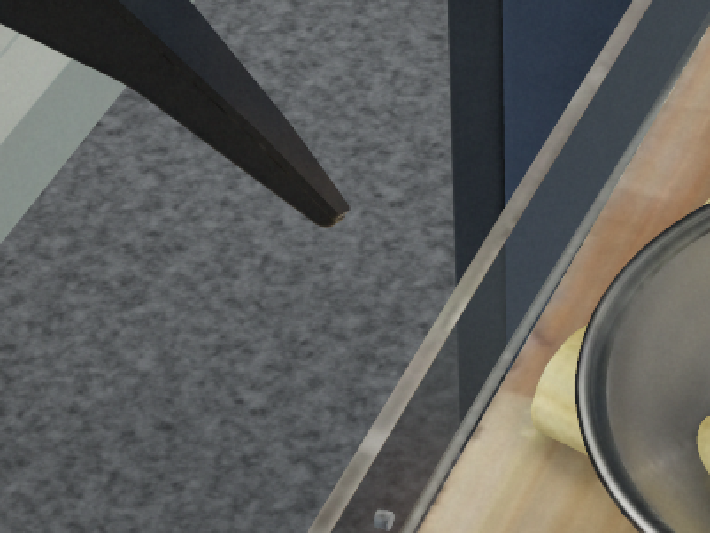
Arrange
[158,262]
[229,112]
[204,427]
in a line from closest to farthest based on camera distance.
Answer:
[229,112] < [204,427] < [158,262]

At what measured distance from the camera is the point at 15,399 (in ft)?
4.339

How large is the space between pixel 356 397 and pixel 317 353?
0.036 meters

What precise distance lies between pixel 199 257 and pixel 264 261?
0.107 feet

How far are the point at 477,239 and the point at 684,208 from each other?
416 millimetres

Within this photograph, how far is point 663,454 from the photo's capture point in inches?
16.34

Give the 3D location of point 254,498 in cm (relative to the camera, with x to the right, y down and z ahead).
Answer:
(-4.5, 10.4, 126.7)

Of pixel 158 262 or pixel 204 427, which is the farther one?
pixel 158 262

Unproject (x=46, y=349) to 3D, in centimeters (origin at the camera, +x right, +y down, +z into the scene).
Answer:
(-14.7, 4.0, 134.7)

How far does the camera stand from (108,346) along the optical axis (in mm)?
1347

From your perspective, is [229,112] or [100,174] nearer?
[229,112]

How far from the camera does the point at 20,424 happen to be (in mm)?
1310

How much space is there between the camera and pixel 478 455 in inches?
17.27

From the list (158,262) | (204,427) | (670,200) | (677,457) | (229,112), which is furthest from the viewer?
(158,262)

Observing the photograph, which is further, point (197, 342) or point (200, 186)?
point (200, 186)

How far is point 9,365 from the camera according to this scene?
134.0 cm

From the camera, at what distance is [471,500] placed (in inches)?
16.99

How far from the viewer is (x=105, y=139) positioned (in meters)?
1.466

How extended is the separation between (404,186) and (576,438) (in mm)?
997

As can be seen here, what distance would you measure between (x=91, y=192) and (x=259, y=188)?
0.280 ft

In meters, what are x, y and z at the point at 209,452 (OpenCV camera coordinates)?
(-0.066, 0.085, 1.290)

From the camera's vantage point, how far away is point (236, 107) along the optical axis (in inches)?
13.75

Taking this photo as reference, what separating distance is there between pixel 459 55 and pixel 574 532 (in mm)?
437
